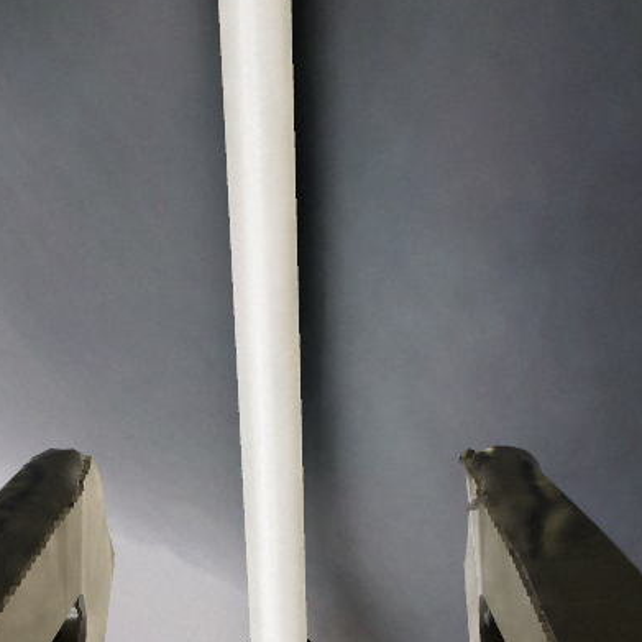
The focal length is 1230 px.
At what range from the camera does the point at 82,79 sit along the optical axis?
0.563 feet

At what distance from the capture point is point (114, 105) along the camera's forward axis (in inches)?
6.77

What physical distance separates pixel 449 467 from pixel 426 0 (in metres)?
0.069

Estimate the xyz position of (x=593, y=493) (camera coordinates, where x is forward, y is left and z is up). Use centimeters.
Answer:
(18.5, -4.1, -2.6)

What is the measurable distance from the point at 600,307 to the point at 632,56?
0.113ft

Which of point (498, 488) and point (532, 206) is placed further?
point (532, 206)

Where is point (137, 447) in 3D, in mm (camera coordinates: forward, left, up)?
(213, 32, -22)

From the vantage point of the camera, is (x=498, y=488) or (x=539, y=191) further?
(x=539, y=191)

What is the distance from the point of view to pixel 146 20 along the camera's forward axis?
16.3 centimetres

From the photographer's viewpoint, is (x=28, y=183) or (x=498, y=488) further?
(x=28, y=183)

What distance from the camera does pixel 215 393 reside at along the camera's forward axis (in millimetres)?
194

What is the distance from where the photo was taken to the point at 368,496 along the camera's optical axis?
7.61 inches

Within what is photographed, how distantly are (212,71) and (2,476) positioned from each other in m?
0.107

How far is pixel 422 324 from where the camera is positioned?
17.5 centimetres

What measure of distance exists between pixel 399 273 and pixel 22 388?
80mm

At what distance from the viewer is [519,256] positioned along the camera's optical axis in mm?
170

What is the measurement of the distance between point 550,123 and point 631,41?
14 mm

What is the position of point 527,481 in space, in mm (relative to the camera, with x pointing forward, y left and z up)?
(98, -17, -13)

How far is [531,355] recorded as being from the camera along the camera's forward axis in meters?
0.176

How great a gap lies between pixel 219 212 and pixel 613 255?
55 mm

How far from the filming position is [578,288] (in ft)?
0.562
